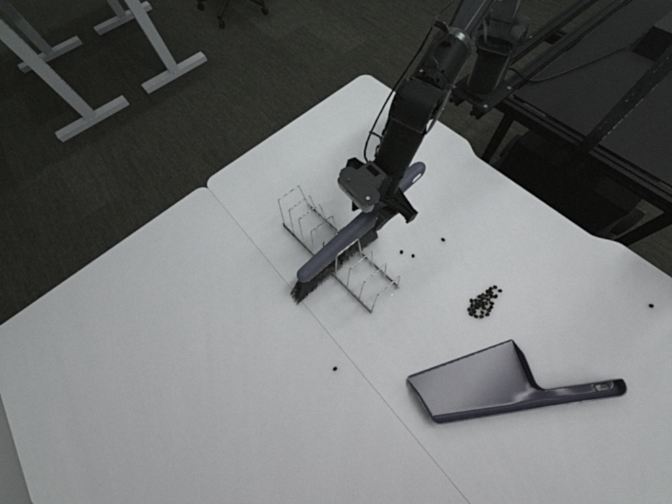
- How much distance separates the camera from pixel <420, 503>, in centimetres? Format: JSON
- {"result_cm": 48.4}
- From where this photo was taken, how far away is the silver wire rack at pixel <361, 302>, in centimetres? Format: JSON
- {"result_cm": 61.3}
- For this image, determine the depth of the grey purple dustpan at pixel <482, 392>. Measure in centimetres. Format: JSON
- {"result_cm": 53.7}
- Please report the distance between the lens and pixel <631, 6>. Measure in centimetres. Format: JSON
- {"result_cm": 91.5}
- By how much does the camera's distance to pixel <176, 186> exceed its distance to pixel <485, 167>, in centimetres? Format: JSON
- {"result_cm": 101.2}
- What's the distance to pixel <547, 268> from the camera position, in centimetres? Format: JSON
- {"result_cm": 62.2}
